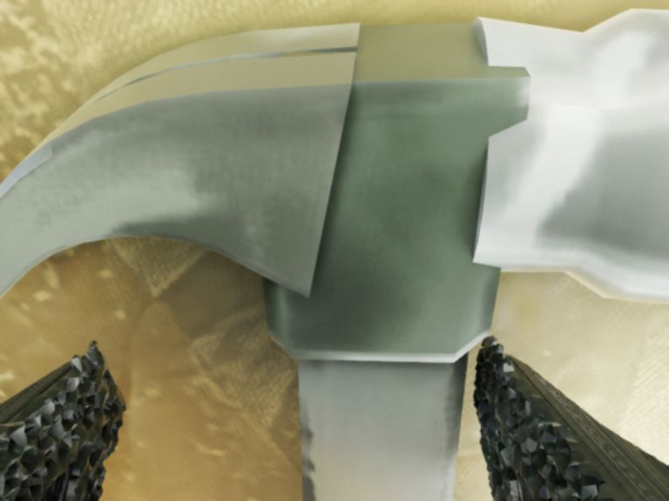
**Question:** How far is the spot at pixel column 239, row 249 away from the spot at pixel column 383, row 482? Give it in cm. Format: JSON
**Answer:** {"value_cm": 6.3}

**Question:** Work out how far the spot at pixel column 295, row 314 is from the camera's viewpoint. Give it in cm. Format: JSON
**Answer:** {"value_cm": 10.1}

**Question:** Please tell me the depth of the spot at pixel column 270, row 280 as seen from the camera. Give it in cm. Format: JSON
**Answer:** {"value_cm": 10.0}

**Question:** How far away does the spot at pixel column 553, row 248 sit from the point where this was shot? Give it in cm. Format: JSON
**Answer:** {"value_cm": 8.9}

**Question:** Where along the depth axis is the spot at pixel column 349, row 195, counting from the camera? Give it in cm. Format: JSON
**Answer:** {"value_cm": 8.8}

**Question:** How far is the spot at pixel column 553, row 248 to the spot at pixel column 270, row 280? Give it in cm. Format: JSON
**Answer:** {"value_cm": 4.2}

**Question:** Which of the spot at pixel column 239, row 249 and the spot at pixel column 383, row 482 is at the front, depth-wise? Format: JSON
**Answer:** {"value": "spot at pixel column 239, row 249"}

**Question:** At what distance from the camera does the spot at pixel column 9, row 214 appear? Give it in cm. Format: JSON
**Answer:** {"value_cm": 9.4}

